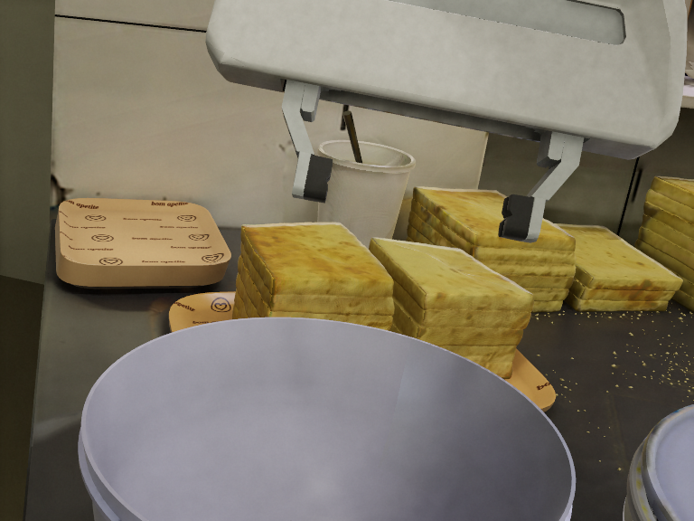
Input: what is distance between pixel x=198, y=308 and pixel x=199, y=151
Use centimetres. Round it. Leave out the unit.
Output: 28
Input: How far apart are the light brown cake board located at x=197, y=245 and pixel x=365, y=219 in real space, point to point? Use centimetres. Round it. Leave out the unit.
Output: 19
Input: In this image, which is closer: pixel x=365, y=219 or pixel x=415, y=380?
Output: pixel x=415, y=380
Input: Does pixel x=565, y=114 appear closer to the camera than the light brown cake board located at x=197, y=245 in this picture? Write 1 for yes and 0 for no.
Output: 1
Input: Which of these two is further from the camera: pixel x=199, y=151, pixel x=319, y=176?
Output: pixel x=199, y=151
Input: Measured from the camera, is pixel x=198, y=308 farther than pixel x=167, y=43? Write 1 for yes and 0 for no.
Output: 0
